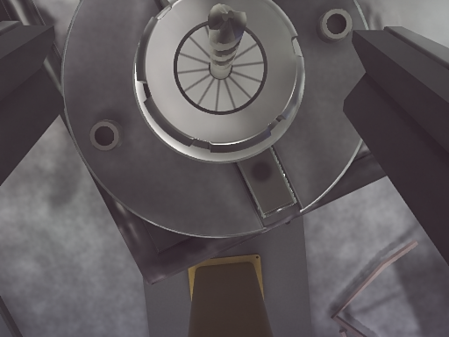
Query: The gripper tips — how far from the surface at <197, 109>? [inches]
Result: About 0.8in from the surface at <197, 109>.
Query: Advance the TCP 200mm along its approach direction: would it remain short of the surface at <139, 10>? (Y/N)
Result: N.
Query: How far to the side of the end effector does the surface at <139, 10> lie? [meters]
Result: Probably 0.028m left.
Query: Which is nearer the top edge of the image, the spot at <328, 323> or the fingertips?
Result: The fingertips are nearer the top of the image than the spot at <328, 323>.
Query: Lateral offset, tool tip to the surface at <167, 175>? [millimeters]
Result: Maybe 18mm left.
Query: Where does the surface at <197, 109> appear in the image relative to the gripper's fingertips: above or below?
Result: The surface at <197, 109> appears below the gripper's fingertips in the image.
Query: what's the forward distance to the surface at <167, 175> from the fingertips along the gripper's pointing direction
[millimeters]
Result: Around 59mm to go.
